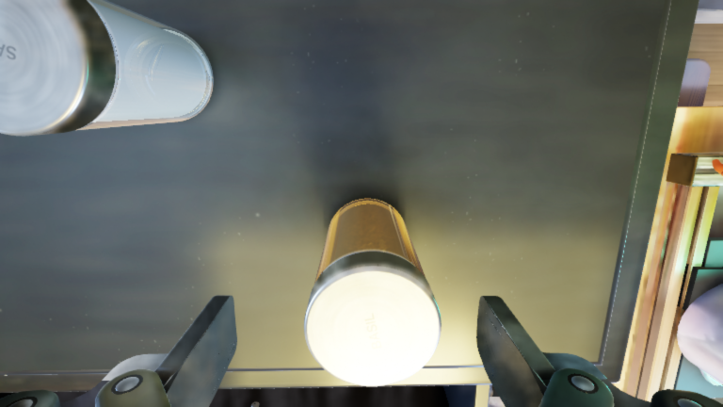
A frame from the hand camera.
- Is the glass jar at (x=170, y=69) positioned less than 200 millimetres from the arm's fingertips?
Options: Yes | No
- Yes
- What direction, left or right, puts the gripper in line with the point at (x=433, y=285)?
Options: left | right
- right
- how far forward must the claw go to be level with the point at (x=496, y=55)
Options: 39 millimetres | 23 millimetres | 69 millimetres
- 69 millimetres
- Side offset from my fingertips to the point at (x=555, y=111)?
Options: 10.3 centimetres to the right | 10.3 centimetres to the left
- 10.3 centimetres to the right
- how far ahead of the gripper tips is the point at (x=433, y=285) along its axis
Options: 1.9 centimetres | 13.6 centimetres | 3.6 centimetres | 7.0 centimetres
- 7.0 centimetres
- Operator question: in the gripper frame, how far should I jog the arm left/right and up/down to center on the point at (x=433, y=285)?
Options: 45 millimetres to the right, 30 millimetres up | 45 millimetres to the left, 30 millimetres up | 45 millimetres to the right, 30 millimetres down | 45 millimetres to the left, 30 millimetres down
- 45 millimetres to the right, 30 millimetres down
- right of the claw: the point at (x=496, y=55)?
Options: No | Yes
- Yes
